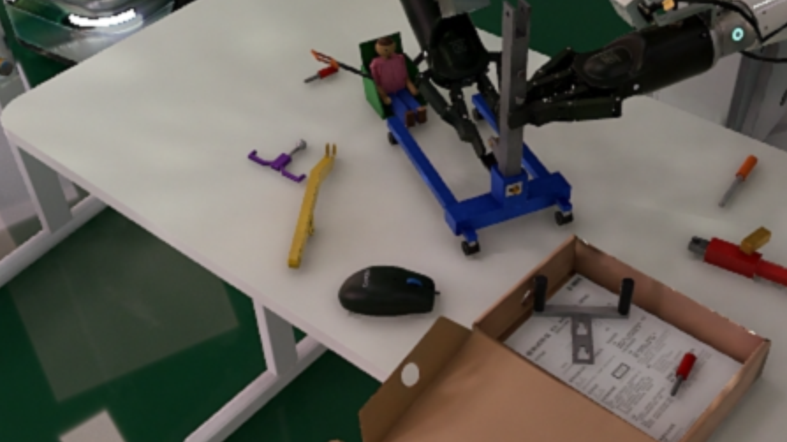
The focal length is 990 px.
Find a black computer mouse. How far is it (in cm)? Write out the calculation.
Location: (411, 287)
Endpoints: (338, 291), (439, 291)
Apparent size = 439 - 338 = 101 px
True size ≈ 11.3 cm
Distance from the camera = focal length × true size / apparent size = 990 × 11.3 / 101 = 110.8 cm
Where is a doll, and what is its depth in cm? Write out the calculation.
Location: (404, 104)
Endpoints: (376, 41), (412, 126)
Apparent size = √((412 - 376)² + (126 - 41)²) = 92 px
True size ≈ 12.7 cm
Distance from the camera = focal length × true size / apparent size = 990 × 12.7 / 92 = 136.7 cm
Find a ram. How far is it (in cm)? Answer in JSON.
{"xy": [740, 265], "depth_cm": 111.2}
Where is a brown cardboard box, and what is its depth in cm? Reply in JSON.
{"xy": [500, 441], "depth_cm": 92.8}
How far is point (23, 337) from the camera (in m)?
2.094
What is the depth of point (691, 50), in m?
1.085
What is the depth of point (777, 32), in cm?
111.8
